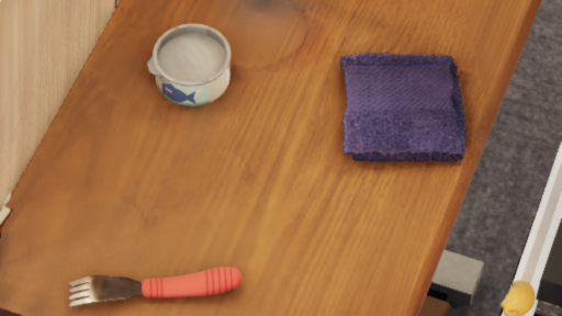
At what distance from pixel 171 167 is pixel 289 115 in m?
0.113

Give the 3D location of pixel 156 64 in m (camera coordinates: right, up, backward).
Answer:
(-0.106, 0.080, -1.567)

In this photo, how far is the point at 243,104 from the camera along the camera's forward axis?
1.582m

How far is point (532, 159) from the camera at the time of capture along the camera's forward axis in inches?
95.30

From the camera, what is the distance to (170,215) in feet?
4.974

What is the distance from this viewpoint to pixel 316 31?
5.347ft

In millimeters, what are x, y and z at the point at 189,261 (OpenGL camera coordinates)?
(-74, -84, -1491)

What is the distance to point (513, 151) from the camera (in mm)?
2427

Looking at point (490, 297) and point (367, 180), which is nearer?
point (367, 180)

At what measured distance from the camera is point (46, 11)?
58.22 inches

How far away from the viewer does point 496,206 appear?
93.58 inches

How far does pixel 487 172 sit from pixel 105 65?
0.913 m

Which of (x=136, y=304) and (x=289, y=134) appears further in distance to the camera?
(x=289, y=134)

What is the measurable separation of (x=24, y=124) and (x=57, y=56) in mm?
68

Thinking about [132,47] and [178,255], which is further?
[132,47]

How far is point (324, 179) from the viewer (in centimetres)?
153.8

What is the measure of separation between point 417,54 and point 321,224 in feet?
0.653
